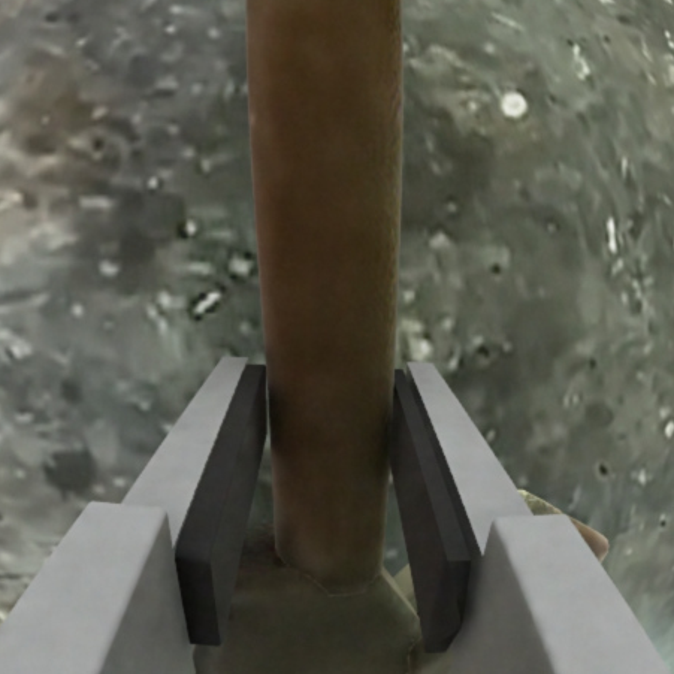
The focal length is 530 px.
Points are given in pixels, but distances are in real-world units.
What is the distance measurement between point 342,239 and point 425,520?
0.113ft

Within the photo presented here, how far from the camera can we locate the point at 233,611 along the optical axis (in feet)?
0.238

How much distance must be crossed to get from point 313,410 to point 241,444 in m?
0.016

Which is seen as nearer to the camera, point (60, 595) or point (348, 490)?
point (60, 595)

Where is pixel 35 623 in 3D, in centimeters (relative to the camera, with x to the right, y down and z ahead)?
(-1.8, 1.7, 2.4)

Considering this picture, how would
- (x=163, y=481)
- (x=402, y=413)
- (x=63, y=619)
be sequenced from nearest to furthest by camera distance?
(x=63, y=619), (x=163, y=481), (x=402, y=413)

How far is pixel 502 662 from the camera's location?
31 millimetres

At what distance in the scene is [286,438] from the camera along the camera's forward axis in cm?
7.3

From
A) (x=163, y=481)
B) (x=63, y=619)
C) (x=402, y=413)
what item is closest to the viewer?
(x=63, y=619)

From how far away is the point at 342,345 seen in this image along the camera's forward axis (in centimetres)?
6.7

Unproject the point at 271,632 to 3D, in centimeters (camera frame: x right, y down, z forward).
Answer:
(-1.0, 4.7, 7.4)

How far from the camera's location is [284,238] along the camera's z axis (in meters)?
0.066

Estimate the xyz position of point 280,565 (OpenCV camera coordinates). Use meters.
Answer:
(-0.009, 0.037, 0.079)

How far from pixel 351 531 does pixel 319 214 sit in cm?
4.5

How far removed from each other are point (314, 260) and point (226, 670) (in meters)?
0.066

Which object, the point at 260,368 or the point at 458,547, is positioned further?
the point at 260,368

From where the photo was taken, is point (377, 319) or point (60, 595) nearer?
point (60, 595)

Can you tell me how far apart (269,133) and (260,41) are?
14 millimetres

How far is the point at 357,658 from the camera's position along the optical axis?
0.077 meters

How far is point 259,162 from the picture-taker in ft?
0.220

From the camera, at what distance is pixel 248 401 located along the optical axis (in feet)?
0.220

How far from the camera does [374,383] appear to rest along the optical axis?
70 mm

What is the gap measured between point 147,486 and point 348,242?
37mm
